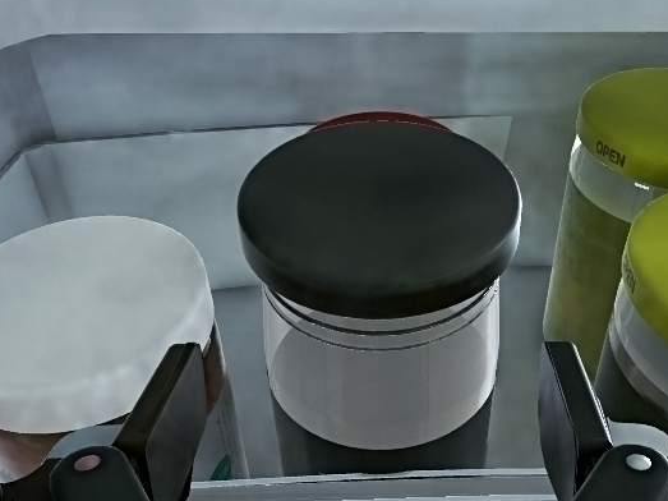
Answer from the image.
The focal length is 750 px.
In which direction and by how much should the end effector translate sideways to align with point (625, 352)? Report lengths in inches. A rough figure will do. right 3 inches
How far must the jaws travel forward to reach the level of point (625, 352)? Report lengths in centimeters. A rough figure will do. roughly 4 centimeters
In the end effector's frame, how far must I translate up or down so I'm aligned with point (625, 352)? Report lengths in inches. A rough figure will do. down 1 inch
